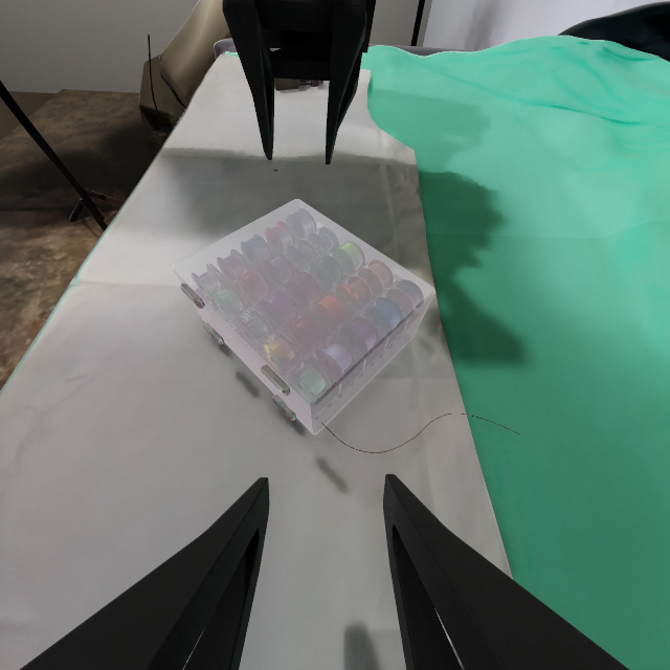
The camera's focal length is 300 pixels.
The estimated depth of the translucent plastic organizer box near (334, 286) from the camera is 17 centimeters.
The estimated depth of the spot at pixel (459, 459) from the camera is 17 centimeters.
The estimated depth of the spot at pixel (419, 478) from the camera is 16 centimeters.
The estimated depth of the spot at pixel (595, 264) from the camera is 26 centimeters.
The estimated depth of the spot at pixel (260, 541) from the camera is 9 centimeters.
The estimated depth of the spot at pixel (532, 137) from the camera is 39 centimeters.
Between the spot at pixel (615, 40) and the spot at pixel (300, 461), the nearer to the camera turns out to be the spot at pixel (300, 461).
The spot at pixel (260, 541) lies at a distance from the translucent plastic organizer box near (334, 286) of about 12 centimeters.
